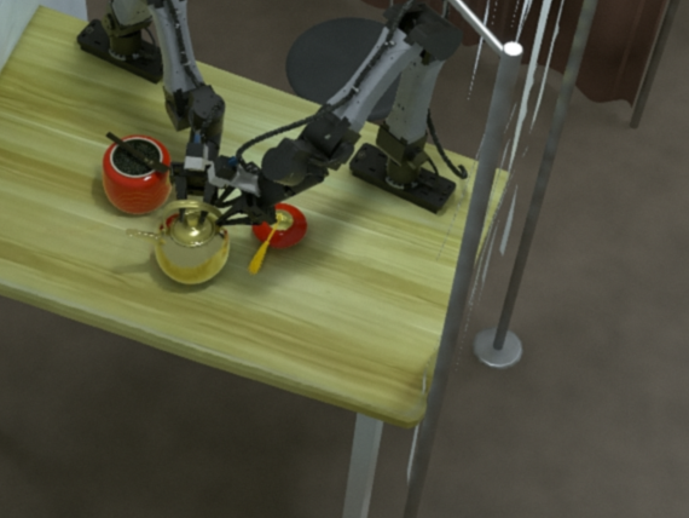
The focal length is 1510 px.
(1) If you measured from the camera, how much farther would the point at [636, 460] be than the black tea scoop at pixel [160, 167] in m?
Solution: 0.68
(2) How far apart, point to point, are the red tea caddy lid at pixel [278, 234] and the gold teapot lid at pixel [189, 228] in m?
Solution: 0.19
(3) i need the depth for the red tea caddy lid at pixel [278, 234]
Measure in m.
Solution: 2.75
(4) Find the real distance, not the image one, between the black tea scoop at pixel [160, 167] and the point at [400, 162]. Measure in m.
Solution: 0.43
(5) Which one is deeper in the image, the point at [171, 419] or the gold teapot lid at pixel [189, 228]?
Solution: point at [171, 419]
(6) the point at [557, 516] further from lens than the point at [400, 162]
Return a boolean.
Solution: True
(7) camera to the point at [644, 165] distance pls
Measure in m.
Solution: 3.92
